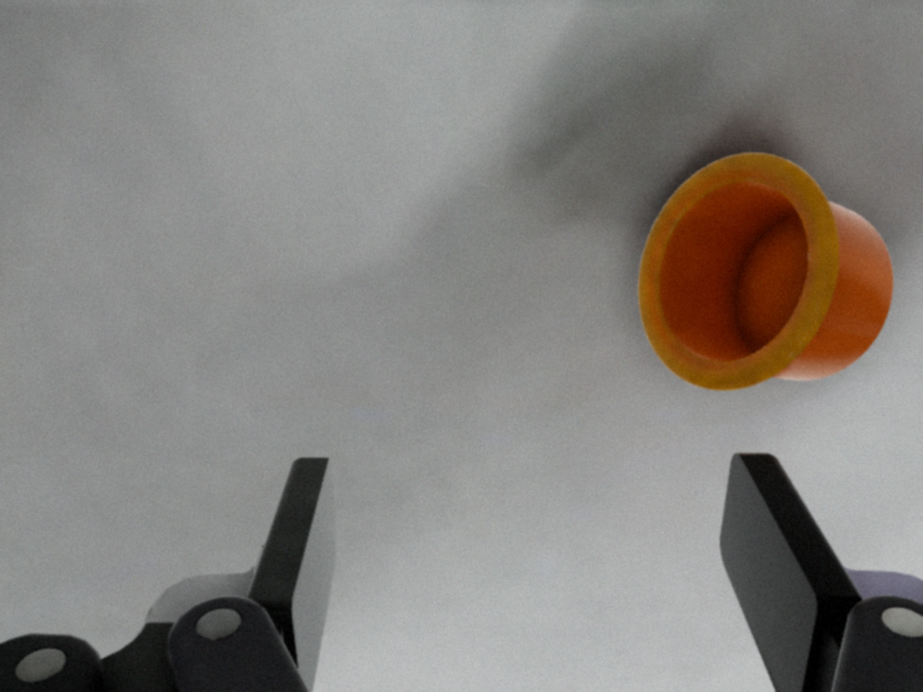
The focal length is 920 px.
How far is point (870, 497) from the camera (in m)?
0.266
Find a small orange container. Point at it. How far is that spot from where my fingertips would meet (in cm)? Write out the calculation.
Where the fingertips would meet: at (529, 485), depth ≈ 15.8 cm
Small orange container: at (751, 312), depth ≈ 22.4 cm
Ahead = object depth - fingertip depth = 22.4 - 15.8 = 6.6 cm
Right of the fingertips ≈ 5.9 cm
Down from the fingertips ≈ -3.2 cm
Distance = √(ahead² + right² + down²) = √(6.6² + 5.9² + (-3.2)²) = 9.4 cm
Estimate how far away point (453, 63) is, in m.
0.209
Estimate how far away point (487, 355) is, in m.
0.246
